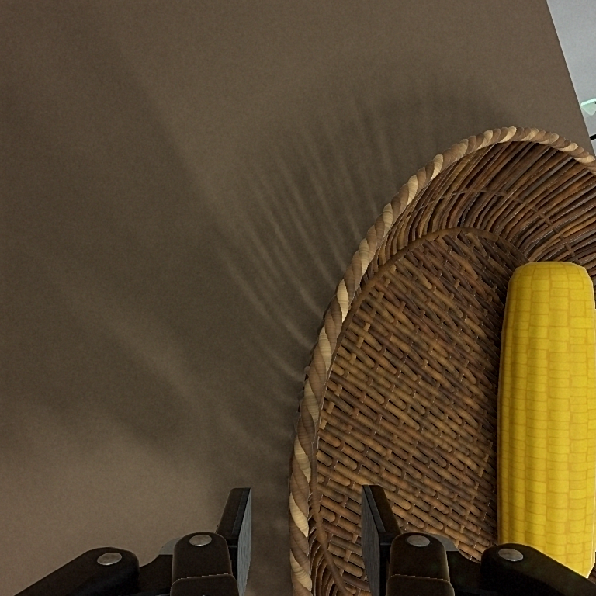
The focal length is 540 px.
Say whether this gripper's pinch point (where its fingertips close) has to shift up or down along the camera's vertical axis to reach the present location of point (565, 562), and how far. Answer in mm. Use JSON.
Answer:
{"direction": "down", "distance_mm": 53}

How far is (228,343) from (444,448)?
0.411 ft

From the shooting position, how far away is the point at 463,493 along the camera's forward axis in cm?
26.5

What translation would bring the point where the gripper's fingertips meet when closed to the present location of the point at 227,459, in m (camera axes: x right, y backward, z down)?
(-0.028, -0.033, -0.008)

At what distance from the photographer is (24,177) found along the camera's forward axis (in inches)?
6.24

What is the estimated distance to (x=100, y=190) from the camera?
0.562 feet

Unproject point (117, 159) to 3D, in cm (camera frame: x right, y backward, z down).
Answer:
(-5.8, -17.4, -4.5)

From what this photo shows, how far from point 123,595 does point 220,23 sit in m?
0.181

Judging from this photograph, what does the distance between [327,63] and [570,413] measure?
0.613 feet

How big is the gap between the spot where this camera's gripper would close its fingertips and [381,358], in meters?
0.084

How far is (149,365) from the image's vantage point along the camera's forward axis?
0.593 ft

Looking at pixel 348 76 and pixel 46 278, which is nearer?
pixel 46 278

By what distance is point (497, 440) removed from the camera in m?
0.273

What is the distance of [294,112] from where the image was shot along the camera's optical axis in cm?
21.6

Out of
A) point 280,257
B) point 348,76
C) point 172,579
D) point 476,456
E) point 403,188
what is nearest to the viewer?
point 172,579

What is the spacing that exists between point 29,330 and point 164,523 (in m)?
0.079

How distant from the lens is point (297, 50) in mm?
216

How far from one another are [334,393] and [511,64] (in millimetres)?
216

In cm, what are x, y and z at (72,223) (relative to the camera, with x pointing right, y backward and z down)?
(-6.9, -16.6, -2.3)

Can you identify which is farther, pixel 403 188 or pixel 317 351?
pixel 403 188

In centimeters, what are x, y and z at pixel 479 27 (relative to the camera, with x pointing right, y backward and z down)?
(9.6, -28.6, -14.3)

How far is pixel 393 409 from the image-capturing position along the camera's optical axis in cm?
23.8

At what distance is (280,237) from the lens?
212 millimetres

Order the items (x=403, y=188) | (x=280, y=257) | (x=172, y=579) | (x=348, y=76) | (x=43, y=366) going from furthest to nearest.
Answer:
(x=348, y=76)
(x=280, y=257)
(x=403, y=188)
(x=43, y=366)
(x=172, y=579)

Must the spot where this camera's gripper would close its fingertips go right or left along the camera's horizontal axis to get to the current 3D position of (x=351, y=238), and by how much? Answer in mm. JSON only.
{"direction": "right", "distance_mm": 21}

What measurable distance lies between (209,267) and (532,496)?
18.1cm
